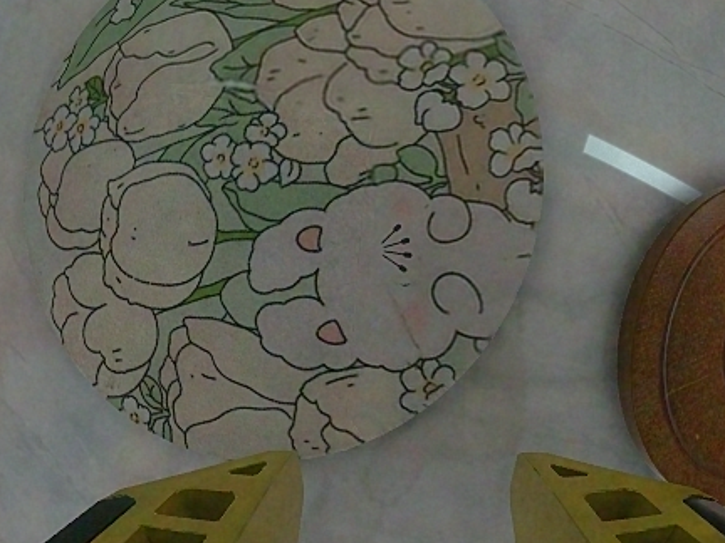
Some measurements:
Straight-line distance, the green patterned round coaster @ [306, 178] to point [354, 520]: 10.5 centimetres.
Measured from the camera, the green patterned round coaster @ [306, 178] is 13.4 centimetres away.
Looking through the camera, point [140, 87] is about 14.2 centimetres away.
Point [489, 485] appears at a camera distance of 13.0 centimetres.
